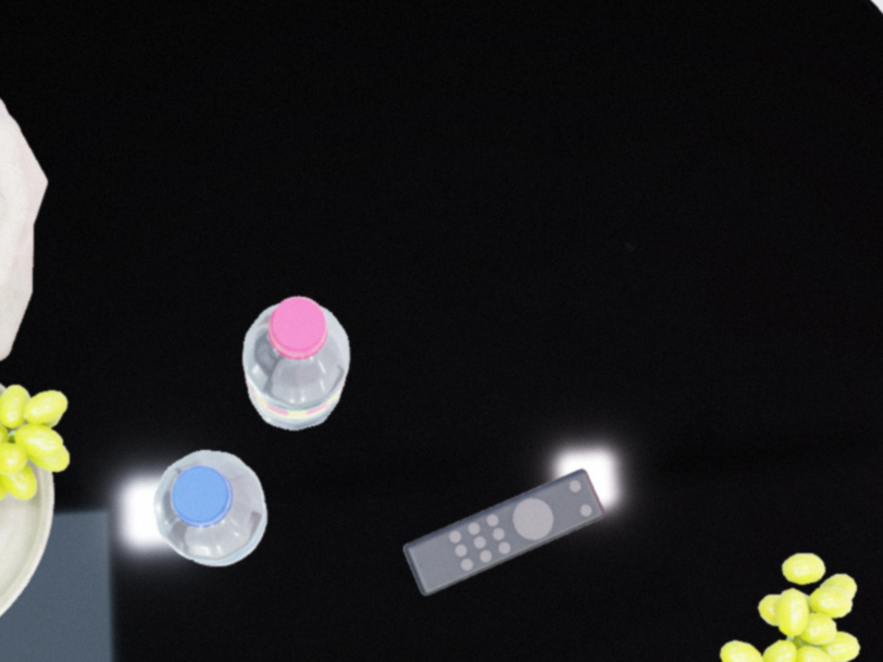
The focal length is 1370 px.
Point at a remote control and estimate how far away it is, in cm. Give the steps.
Position in the image: (577, 500)
Edge pixels: (412, 571), (595, 491)
Size in the image = √((595 − 412)² + (571 − 491)²) = 200 px
True size ≈ 13.8 cm
Distance = focal length × true size / size in the image = 1370 × 13.8 / 200 = 94.5 cm
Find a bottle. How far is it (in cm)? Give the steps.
Position in the image: (285, 395)
Edge pixels: (243, 366), (347, 369)
Size in the image = √((347 − 243)² + (369 − 366)²) = 104 px
True size ≈ 6.0 cm
Distance = focal length × true size / size in the image = 1370 × 6.0 / 104 = 79.0 cm
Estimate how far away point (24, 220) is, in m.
0.796
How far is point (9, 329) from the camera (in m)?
0.913
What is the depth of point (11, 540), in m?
0.904
